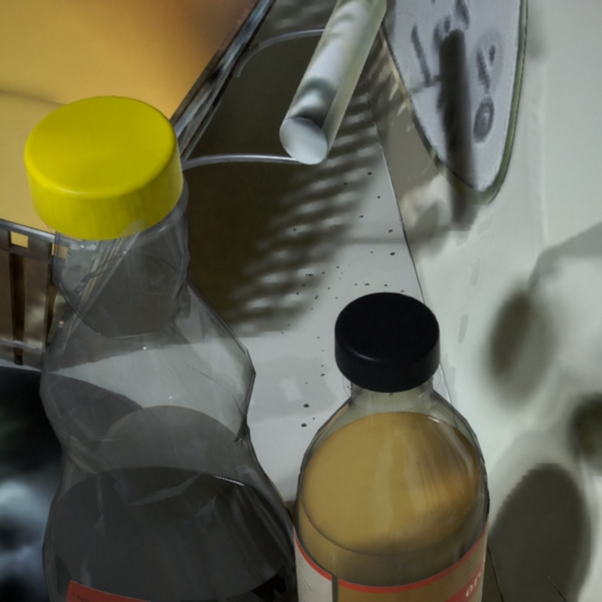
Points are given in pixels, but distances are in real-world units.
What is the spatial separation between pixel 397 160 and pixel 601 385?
0.222 meters

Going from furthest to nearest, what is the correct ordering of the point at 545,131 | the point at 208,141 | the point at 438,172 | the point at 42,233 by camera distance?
the point at 208,141 > the point at 438,172 > the point at 545,131 > the point at 42,233

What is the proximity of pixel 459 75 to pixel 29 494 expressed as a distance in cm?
26.9

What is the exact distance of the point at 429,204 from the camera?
80.9 cm

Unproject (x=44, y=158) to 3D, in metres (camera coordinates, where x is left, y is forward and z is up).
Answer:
(0.072, 0.500, 0.040)

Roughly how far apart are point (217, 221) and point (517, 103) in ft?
0.556

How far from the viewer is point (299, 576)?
23.56 inches

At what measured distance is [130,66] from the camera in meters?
0.876

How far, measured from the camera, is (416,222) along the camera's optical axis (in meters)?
0.818

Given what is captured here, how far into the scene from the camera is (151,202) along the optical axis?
0.499 metres

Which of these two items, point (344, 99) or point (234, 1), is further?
point (234, 1)

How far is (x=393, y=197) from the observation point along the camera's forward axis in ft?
2.772

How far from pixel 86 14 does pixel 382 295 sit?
378mm

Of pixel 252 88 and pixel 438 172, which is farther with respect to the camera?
pixel 252 88

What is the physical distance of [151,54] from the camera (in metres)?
0.868

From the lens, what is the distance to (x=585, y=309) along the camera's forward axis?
68.7 cm

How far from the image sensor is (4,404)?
741 mm

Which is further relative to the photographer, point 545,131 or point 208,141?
point 208,141

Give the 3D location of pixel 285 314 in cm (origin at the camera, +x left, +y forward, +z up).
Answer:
(0.7, 79.5, -0.6)

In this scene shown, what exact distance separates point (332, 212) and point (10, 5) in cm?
19.4

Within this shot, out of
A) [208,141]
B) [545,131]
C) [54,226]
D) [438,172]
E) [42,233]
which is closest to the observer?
[54,226]

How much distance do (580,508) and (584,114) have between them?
176 mm

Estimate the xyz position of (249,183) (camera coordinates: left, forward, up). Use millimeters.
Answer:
(25, 859, 57)
